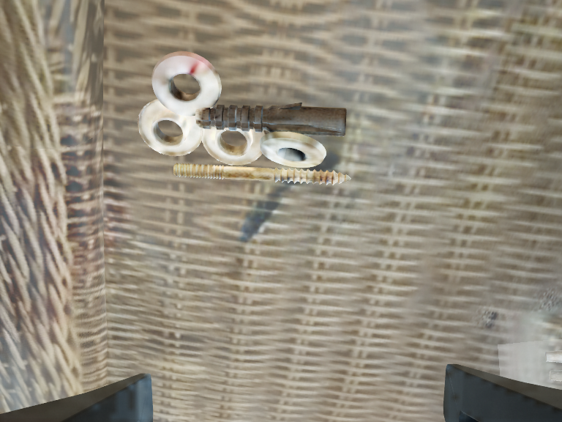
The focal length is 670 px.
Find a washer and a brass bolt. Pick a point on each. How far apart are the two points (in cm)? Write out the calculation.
Washer: at (209, 87), depth ≈ 23.0 cm
Brass bolt: at (284, 176), depth ≈ 25.1 cm
Gap in the image plane ≈ 3.9 cm
Depth gap = 25.1 - 23.0 = 2.1 cm
Distance = √(gap in the image plane² + depth gap²) = √(3.9² + 2.1²) = 4.4 cm
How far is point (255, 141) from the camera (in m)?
0.247
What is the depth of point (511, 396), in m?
0.128
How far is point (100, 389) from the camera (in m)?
0.146
